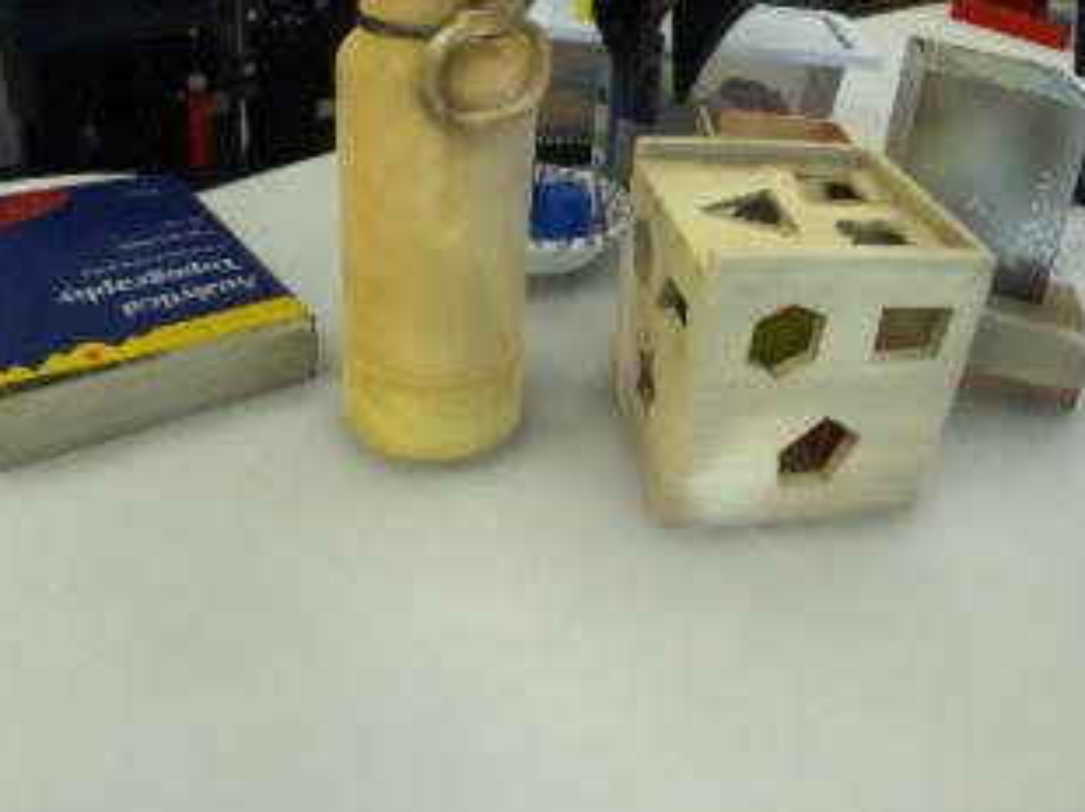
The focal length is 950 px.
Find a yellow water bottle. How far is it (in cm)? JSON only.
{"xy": [463, 386], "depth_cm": 44.3}
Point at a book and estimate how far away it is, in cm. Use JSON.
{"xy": [120, 281], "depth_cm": 53.0}
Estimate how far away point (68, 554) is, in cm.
39.7
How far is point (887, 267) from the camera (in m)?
0.363
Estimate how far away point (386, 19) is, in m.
0.380
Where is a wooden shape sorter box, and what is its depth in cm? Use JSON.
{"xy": [908, 313], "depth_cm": 43.0}
